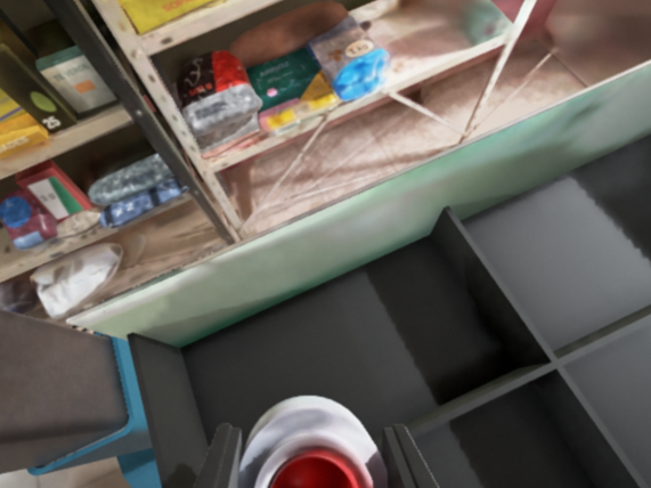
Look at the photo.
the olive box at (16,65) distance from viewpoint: 0.526 meters
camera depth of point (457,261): 0.218 meters
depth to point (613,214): 0.239 meters
